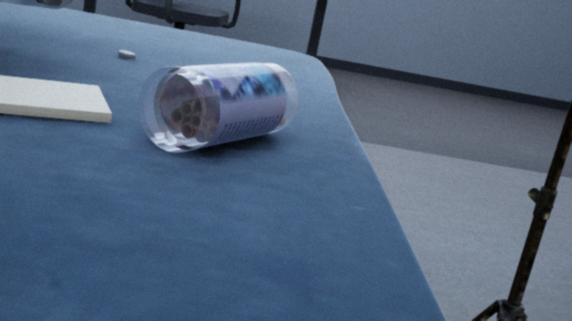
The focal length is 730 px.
Prompt: What's the camera depth reading for the black tripod at 533,241? Answer in centimetres. Leave out the unit.
Response: 117.3

Prompt: What's the camera depth reading for the clear jar at 245,98? Answer in centimetres. Leave out the unit.
Response: 45.8

Prompt: What's the camera depth reading for the surface at 52,26? Answer in centimetres. Leave out the unit.
Response: 81.4

